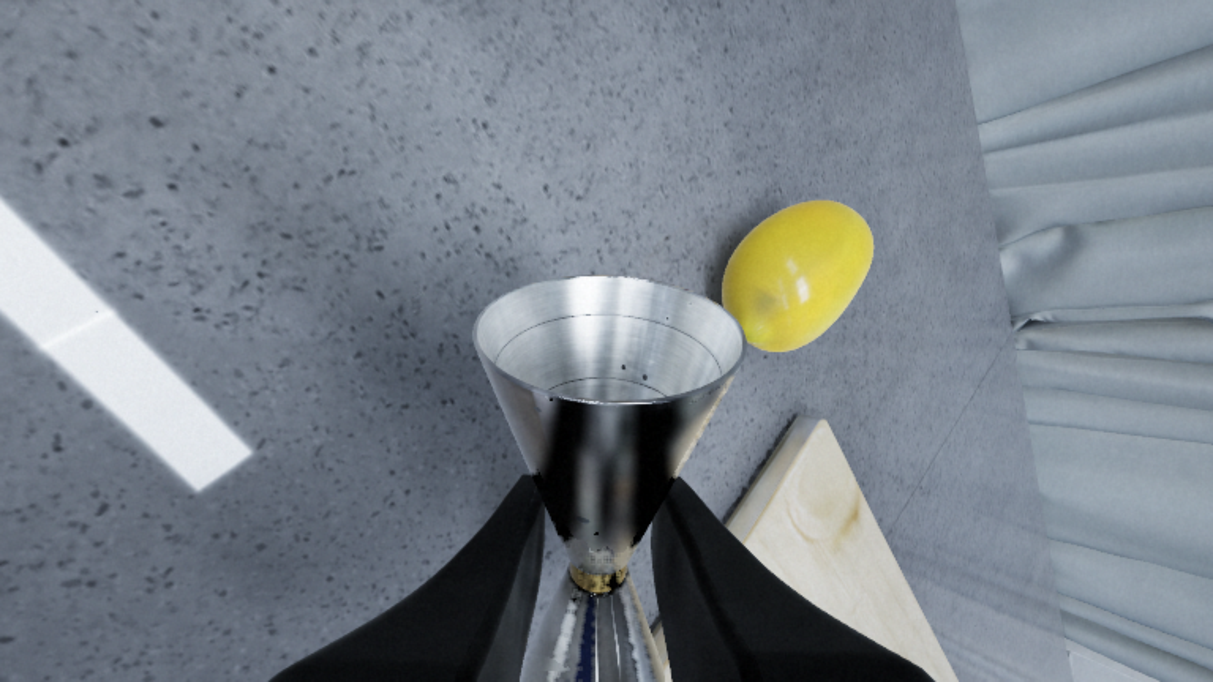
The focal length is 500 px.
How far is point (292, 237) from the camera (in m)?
0.155
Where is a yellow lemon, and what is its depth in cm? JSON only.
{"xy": [796, 277], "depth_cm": 21.0}
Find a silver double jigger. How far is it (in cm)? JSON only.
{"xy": [583, 431], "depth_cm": 7.3}
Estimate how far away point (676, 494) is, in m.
0.106
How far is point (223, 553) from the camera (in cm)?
15.1
